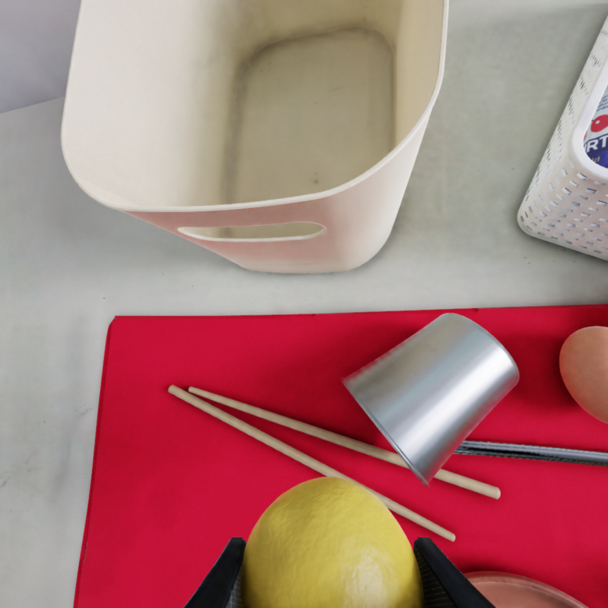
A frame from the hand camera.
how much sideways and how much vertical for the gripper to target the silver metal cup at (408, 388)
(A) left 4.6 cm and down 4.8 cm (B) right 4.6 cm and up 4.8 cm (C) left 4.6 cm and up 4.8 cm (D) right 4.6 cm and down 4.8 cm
B
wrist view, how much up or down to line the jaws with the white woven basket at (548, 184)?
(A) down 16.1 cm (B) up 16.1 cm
B
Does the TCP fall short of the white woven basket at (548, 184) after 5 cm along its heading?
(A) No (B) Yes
B
